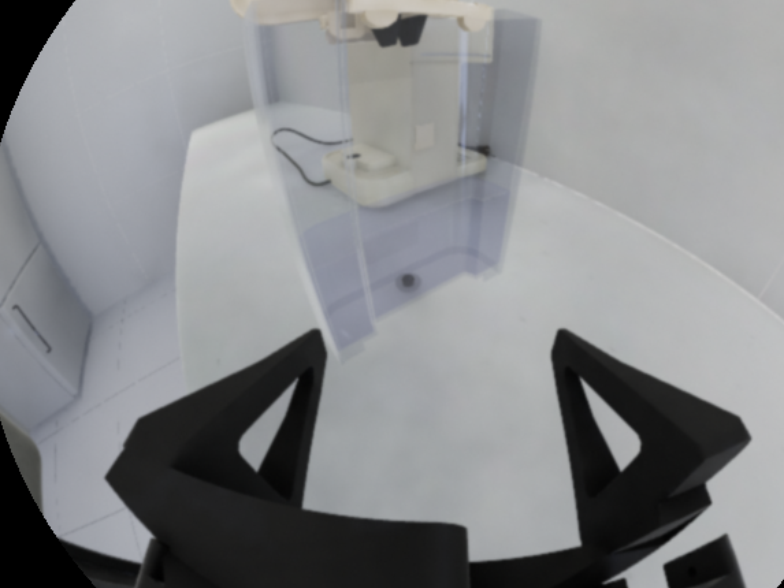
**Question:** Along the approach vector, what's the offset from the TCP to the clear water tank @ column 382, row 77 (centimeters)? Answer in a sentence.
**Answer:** Along where the gripper points, the separation between its tips and the clear water tank @ column 382, row 77 is 8.8 cm.

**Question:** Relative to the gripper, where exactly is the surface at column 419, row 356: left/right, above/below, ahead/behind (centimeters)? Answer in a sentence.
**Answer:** Reaching the surface at column 419, row 356 means the fingers travel 1.5 cm to the left, 9.5 cm down and 8.9 cm forward.

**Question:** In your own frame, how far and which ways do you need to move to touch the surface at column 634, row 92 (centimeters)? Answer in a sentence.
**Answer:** Along the gripper's own axes, the surface at column 634, row 92 is offset from the fingertips by 26.7 cm to the right, 13.5 cm up and 31.6 cm forward.

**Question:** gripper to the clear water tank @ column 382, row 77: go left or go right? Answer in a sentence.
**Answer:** The clear water tank @ column 382, row 77 is positioned to the gripper's left.

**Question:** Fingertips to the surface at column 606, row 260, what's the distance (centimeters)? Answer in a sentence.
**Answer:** From the end effector fingertips to the surface at column 606, row 260 it is 30.1 cm.

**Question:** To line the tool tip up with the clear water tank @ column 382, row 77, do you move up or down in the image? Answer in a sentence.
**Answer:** Judging by the wrist camera, the tool tip reaches alignment with the clear water tank @ column 382, row 77 by moving up.

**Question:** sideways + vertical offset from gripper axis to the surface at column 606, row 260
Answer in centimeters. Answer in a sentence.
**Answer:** The alignment correction needed for the surface at column 606, row 260 in the gripper's frame is 20.0 cm to the right and 7.4 cm down.

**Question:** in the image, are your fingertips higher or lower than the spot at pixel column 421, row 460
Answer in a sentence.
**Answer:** The fingertips are higher in the image.

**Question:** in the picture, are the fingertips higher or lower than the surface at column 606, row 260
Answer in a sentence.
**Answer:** The fingertips are lower in the picture.

